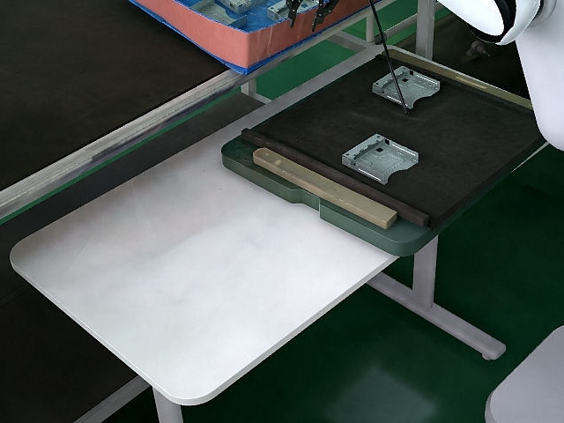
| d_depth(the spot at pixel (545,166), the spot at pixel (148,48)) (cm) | 123 |
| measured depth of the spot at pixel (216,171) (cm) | 207 |
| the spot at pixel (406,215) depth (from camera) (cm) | 182 |
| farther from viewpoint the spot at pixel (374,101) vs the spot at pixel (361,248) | spot at pixel (374,101) |
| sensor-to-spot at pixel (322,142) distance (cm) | 204 |
